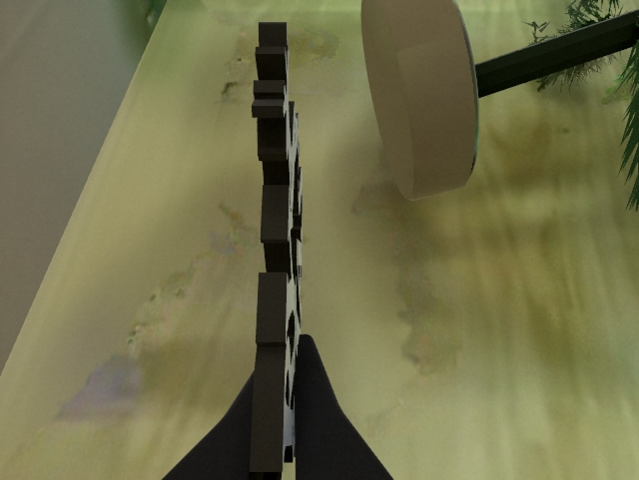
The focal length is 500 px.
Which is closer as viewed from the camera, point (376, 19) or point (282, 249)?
point (282, 249)

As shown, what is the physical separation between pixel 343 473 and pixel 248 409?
2.7 centimetres

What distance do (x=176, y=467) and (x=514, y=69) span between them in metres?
0.16

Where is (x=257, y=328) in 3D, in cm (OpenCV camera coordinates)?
(-0.9, 1.2, 7.0)

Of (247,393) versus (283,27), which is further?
(247,393)

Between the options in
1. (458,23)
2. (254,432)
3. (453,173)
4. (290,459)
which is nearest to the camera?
(254,432)

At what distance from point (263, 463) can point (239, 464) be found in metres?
0.01

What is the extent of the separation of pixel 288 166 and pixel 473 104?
0.296 feet

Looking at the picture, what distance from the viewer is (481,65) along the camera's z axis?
17.1cm

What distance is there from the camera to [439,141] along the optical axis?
0.15 metres

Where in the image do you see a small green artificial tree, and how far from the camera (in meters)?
[411,60], 0.143 meters

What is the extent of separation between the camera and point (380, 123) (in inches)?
8.11

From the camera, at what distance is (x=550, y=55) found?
0.553ft

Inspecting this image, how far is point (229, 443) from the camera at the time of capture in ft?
0.26

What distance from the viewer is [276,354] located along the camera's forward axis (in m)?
0.07

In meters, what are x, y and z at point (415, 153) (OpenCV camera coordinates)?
(0.030, -0.027, 0.156)

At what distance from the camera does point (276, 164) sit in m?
0.08

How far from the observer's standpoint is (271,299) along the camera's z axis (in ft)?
0.24
